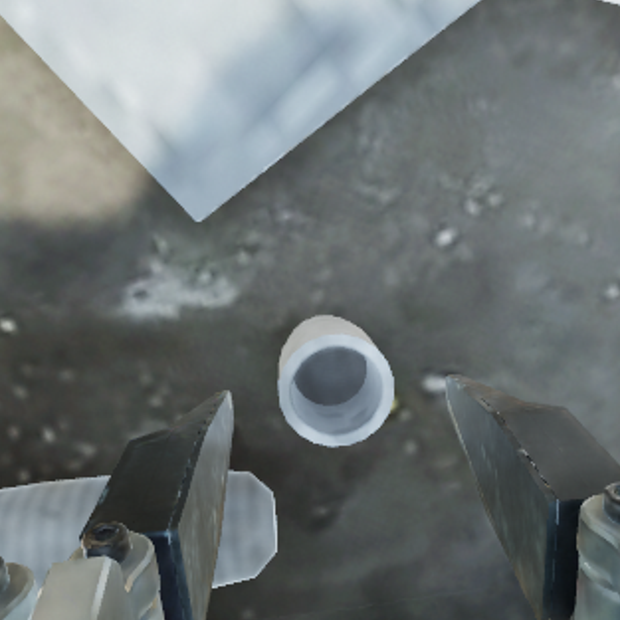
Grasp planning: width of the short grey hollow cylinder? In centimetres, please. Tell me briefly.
About 2.6 cm, judging by the image.
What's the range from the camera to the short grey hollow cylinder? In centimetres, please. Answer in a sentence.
The short grey hollow cylinder sits about 16.8 cm away.
